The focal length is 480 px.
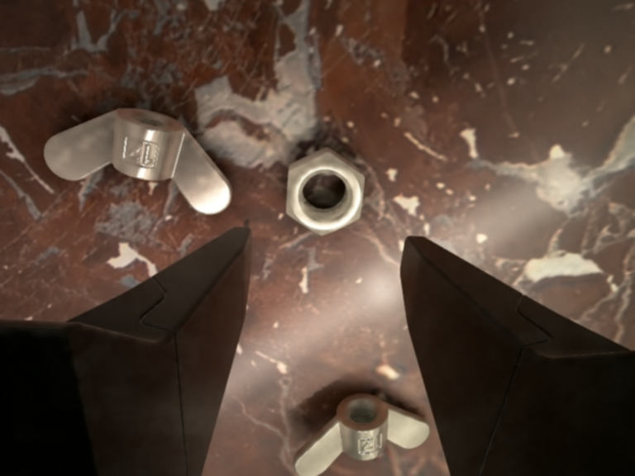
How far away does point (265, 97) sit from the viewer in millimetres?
148

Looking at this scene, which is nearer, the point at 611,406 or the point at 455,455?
the point at 611,406

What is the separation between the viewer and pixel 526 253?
0.553 feet

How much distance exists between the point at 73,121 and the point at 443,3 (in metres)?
0.118

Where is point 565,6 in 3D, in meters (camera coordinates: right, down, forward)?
(0.074, -0.069, 0.142)

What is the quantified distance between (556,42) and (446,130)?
0.041m

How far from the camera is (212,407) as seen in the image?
0.277 ft

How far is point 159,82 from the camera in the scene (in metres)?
0.146

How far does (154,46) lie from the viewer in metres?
0.143

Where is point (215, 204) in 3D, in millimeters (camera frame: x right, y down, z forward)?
(-32, -11, 151)

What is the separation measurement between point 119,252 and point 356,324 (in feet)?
0.287

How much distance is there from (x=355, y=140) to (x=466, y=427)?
98 mm

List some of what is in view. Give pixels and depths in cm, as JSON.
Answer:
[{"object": "wing nut", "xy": [346, 429], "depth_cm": 17.1}, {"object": "silver nut", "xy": [318, 158], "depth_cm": 14.3}]

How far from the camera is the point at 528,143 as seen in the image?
15.5cm

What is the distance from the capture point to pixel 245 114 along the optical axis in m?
0.150

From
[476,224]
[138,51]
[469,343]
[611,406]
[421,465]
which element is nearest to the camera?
[611,406]

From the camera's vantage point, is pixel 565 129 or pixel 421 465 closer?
pixel 565 129

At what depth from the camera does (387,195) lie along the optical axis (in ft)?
0.525
